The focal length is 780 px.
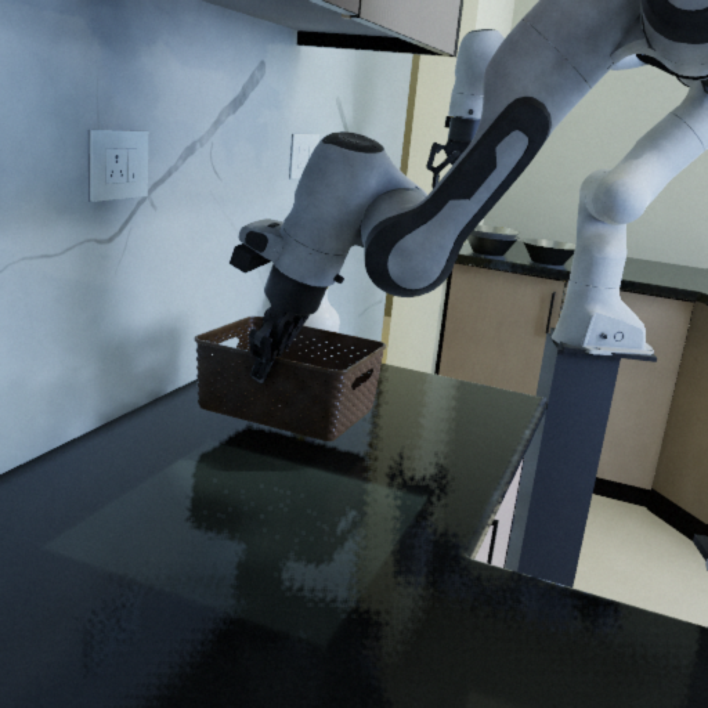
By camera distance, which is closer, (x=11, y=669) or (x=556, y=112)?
(x=11, y=669)

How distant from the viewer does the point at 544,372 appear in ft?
6.04

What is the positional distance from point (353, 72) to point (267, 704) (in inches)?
56.03

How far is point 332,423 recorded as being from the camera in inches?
40.91

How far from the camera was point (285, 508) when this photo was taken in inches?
37.32

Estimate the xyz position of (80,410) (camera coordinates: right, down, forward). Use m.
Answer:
(-0.379, 0.078, 1.078)

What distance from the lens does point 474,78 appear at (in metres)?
1.60

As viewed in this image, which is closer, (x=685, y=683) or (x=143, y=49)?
(x=685, y=683)

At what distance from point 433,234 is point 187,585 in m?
0.45

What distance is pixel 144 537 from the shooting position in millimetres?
855

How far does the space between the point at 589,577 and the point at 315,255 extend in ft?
6.30

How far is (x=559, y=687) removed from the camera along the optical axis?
688 mm

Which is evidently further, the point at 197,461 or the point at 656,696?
the point at 197,461

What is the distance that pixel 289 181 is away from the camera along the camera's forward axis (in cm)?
153.9

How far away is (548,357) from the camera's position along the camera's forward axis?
1815 mm

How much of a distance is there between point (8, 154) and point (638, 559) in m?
2.37

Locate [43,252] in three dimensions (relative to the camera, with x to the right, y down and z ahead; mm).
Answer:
(-380, -125, 953)
